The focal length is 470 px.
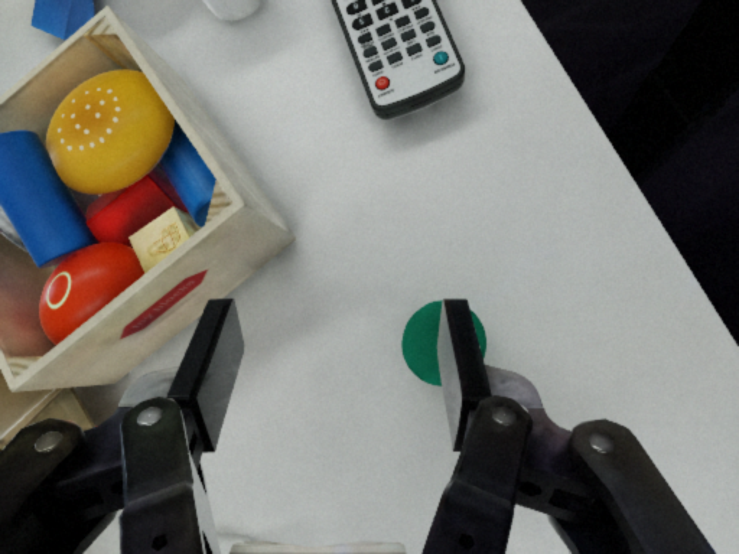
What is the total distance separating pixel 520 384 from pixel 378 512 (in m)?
0.15

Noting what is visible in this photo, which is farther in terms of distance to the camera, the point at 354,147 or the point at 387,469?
the point at 354,147

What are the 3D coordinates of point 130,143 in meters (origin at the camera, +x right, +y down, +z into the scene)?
(-0.113, -0.063, 0.224)

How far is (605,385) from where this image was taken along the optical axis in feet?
0.71

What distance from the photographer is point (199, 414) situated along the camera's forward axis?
0.11 m

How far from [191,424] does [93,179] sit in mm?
169

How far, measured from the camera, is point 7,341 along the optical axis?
216 millimetres

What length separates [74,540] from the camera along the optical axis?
101 mm

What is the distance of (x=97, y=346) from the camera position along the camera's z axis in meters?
0.22

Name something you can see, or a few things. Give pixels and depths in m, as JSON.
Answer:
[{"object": "orange toy bun", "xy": [110, 147], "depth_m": 0.223}, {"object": "blue cylinder", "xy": [55, 218], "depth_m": 0.225}]

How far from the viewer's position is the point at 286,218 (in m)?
0.26

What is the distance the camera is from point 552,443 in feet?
0.33

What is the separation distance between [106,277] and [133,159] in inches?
2.26

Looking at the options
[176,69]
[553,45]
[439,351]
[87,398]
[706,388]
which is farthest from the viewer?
[553,45]

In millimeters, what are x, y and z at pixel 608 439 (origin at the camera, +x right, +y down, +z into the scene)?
(48, 32, 94)

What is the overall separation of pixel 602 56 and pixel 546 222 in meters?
0.97

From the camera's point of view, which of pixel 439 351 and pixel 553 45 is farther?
pixel 553 45

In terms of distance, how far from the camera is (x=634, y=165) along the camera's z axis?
2.311ft
